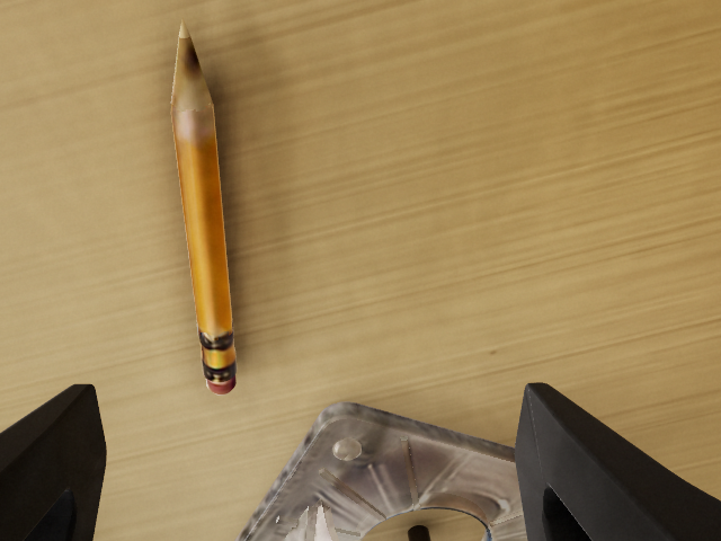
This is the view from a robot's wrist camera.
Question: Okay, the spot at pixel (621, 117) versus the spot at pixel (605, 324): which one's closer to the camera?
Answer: The spot at pixel (621, 117).

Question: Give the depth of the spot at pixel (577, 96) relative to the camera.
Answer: 14.5 centimetres.

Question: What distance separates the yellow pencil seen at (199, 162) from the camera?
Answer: 13.4 centimetres.

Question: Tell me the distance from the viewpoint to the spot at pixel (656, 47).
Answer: 14.1 centimetres.

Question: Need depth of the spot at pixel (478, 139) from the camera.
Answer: 14.8 centimetres.

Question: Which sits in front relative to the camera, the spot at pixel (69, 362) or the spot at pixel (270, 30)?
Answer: The spot at pixel (270, 30).

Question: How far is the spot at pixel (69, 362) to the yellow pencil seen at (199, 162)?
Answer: 6.3 centimetres.

